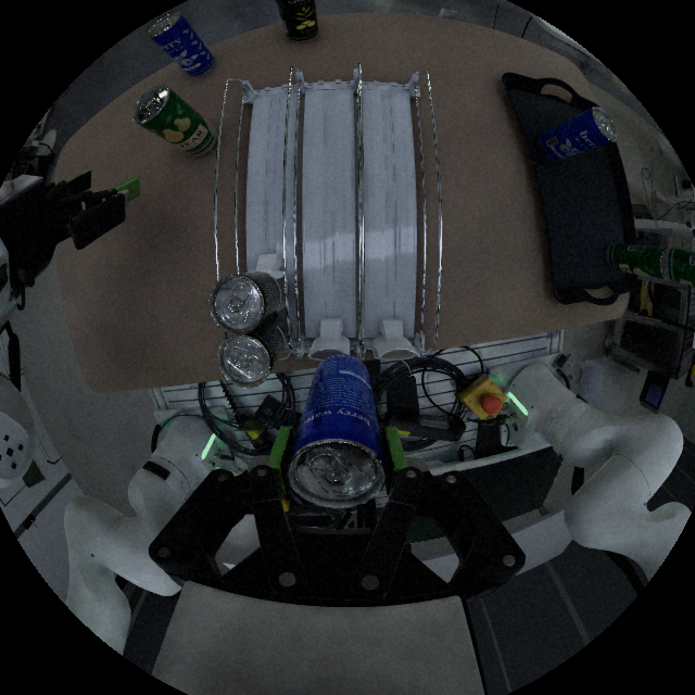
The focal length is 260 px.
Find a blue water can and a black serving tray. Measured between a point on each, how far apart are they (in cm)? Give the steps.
Blue water can: pixel (345, 453), depth ≈ 12.3 cm
Black serving tray: pixel (572, 194), depth ≈ 26.8 cm
Gap across the image ≈ 48.2 cm
Depth gap = 26.8 - 12.3 = 14.5 cm
Total distance = sqrt(gap across the image^2 + depth gap^2) = sqrt(48.2^2 + 14.5^2) = 50.3 cm
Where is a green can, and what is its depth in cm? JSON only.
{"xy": [186, 125], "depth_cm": 18.4}
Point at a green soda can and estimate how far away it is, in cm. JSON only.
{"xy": [619, 252], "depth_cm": 25.7}
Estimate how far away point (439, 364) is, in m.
0.496
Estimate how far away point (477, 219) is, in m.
0.297
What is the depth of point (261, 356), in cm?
22.5
